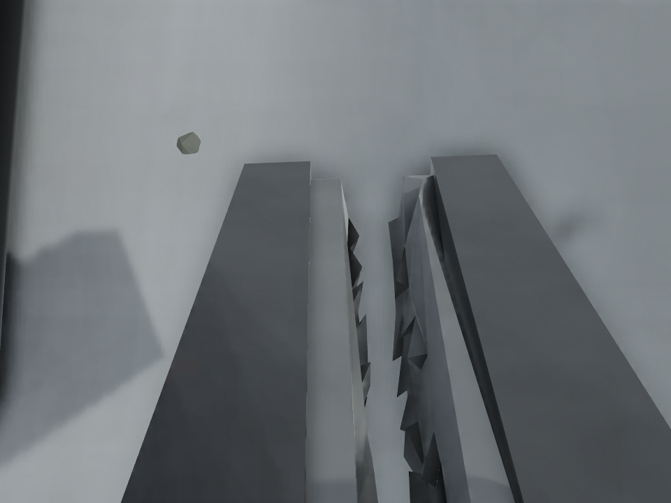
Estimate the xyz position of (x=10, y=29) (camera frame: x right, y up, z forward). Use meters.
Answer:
(-0.031, 0.021, 0.095)

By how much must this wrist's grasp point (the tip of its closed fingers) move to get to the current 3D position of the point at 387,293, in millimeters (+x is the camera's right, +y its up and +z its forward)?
(3, -3, 36)

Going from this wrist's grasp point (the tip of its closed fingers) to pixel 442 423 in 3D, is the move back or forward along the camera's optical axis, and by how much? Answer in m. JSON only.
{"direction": "back", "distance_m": 0.025}

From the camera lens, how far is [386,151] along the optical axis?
0.334 feet

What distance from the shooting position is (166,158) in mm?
104

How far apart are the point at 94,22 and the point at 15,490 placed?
5.4cm

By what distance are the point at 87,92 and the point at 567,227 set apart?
2.02 inches

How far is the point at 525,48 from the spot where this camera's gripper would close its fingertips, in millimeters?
39

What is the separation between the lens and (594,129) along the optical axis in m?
0.099

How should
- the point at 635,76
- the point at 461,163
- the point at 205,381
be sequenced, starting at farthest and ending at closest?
the point at 635,76 > the point at 461,163 > the point at 205,381

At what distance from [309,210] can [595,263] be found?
51mm

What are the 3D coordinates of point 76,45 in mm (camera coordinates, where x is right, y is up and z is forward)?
(-27, 21, 102)

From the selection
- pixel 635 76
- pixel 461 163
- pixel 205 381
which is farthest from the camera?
pixel 635 76

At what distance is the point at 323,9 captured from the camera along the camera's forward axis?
0.325 feet

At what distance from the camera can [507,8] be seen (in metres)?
0.098

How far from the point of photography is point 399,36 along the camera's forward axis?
99mm

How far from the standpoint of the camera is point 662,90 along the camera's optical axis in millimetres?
98

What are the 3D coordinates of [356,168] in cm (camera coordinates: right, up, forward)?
(0.2, 0.8, 10.3)

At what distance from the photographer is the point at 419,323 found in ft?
0.177

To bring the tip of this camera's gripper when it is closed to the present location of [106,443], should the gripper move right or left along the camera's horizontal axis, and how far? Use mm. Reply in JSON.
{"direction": "left", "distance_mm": 28}

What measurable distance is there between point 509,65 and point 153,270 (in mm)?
43

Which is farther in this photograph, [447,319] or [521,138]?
[521,138]

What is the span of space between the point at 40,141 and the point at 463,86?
44mm

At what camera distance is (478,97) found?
10.0cm

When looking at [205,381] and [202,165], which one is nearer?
[205,381]

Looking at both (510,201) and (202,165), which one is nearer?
(510,201)
